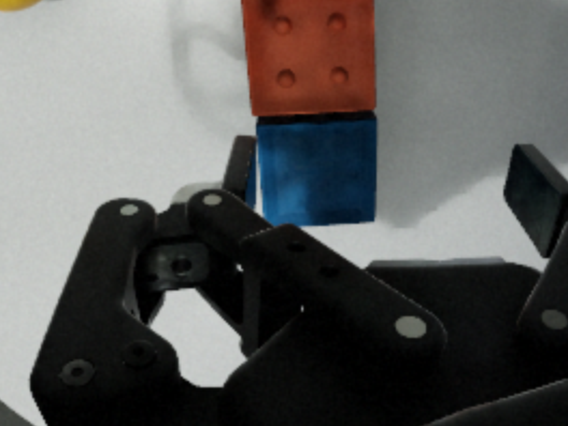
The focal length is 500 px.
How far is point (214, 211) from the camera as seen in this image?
111 millimetres

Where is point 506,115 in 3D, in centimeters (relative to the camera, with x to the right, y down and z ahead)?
(13.0, -5.3, 26.8)

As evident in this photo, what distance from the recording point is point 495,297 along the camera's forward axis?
0.297 ft

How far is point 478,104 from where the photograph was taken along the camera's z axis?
0.264m

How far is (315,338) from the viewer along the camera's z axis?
0.083 metres

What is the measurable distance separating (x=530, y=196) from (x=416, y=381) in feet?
0.302

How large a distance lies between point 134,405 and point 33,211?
27.1 cm

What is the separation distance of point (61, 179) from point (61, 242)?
1.91 inches

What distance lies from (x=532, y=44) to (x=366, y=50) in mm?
119

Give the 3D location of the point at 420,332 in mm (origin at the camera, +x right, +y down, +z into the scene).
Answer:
(21, 19, 74)

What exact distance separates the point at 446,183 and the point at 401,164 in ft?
0.107

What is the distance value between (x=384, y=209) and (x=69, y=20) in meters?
0.210

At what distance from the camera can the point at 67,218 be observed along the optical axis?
0.303m

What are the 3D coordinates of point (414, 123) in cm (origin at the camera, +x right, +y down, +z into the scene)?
(7.3, -4.8, 27.0)

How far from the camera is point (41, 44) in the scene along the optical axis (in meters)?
0.243

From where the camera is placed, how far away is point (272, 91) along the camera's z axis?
0.681ft

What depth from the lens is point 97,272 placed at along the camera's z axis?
3.57 inches

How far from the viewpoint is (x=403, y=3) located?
9.24 inches
